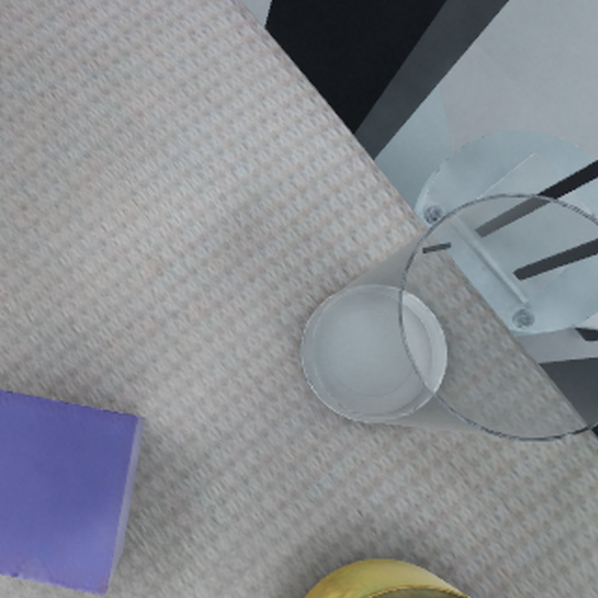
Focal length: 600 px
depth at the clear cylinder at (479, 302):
296 mm.
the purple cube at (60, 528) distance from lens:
228 mm.
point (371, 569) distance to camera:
306 mm.
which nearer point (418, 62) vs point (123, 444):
Point (123, 444).
